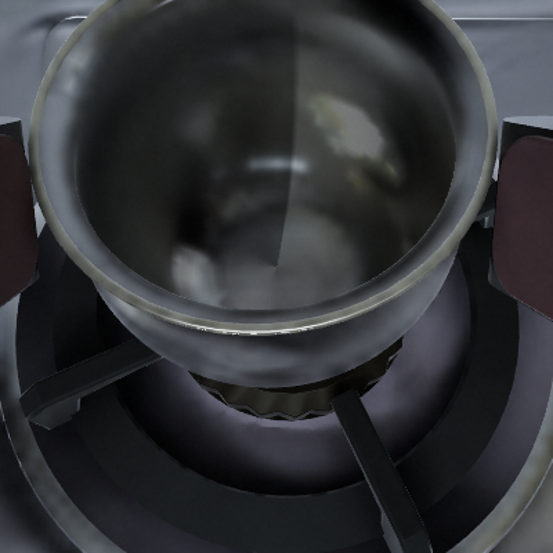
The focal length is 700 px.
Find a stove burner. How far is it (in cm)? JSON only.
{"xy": [354, 512], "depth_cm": 22.6}
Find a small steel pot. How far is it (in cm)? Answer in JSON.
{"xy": [360, 145], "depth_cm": 20.7}
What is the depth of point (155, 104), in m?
0.19
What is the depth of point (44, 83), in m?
0.15
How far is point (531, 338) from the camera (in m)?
0.26
